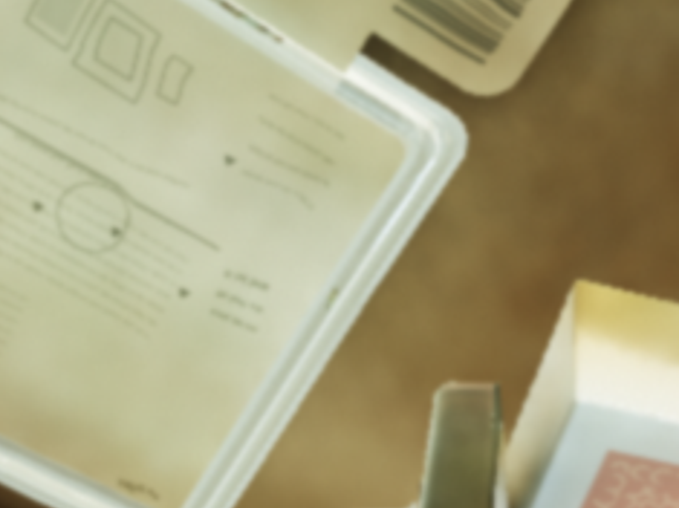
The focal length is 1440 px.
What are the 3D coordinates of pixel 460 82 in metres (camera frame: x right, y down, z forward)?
(0.023, -0.033, 0.277)

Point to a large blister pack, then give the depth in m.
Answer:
(125, 76), 0.283 m

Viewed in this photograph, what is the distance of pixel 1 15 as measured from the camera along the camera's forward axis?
0.922ft

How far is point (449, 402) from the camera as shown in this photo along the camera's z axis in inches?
5.97

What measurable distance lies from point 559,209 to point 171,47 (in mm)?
87

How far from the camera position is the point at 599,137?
0.301 meters

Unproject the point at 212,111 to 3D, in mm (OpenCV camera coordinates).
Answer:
(-23, -27, 284)

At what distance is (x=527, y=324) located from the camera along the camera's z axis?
32.0 cm

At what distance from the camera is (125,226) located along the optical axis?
0.296 meters

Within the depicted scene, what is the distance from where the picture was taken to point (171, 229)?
295 millimetres

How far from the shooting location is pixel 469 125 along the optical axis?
303mm

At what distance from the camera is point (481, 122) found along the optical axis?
0.303 m
